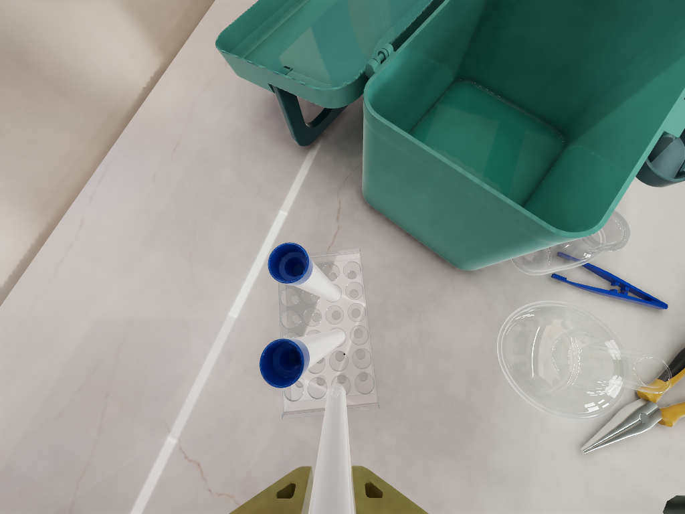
Prompt: Depth of the pliers seen at [643, 415] from the viewer? Answer in a sentence.
Response: The camera is 208 millimeters from the pliers seen at [643, 415].

Prompt: which of the clear round container seen at [562, 338] and the blue tweezers seen at [641, 294] does the camera see from farther away
Answer in a sentence.
Response: I'd go with the blue tweezers.

Prompt: Taking point [504, 307] as the reference, how far behind it is point [259, 101] in depth? Tell me briefly.
Response: Roughly 66 millimeters.

Prompt: How far would I have to move to get from the pliers seen at [643, 415] to the clear round container seen at [562, 338] in a straight line? Answer in a sentence.
Response: That's roughly 112 millimeters.

